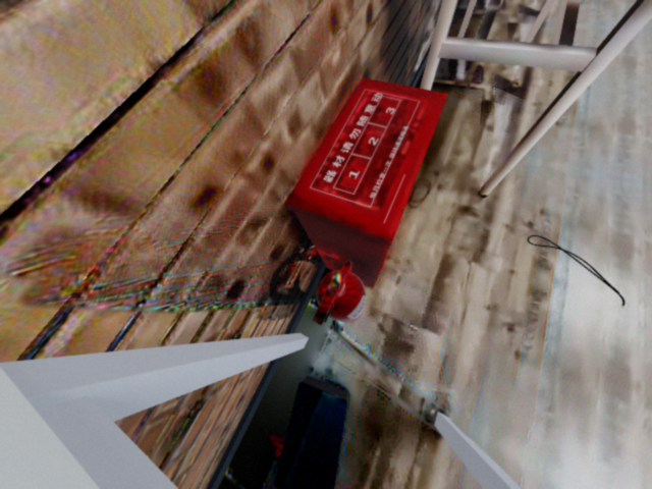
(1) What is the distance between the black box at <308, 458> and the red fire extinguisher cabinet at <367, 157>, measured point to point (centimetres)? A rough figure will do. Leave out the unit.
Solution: 80
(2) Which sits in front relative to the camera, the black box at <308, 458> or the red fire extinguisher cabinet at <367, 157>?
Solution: red fire extinguisher cabinet
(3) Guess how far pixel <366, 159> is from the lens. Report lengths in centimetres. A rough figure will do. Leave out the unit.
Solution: 39
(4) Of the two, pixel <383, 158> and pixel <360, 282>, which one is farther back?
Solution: pixel <360, 282>
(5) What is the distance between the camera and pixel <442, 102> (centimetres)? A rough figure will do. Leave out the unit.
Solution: 42
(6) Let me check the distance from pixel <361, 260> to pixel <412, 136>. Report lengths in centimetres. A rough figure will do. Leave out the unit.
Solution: 29
